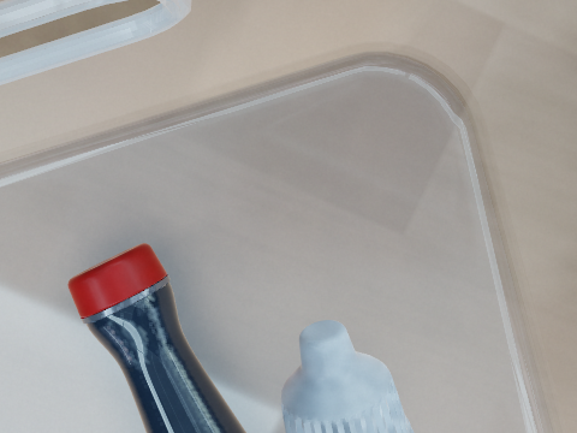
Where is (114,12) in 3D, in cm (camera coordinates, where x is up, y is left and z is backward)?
(4.2, 3.5, -15.2)

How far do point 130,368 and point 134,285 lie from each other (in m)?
0.017

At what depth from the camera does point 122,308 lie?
0.138m

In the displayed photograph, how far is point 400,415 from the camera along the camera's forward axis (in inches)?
3.69

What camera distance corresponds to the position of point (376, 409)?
0.293 feet

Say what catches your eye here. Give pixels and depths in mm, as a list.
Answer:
- dark blue shaker (164, 372): 142 mm

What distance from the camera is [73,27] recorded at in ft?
0.499

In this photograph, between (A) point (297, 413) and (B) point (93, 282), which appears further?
(B) point (93, 282)

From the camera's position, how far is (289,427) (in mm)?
94

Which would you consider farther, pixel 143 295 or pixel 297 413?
pixel 143 295

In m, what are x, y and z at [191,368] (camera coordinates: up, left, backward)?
(-0.030, 0.019, -0.145)

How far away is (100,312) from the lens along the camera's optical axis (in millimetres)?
138

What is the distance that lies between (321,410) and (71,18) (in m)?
0.102

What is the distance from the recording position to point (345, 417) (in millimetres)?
88

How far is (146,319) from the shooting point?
14.0 centimetres
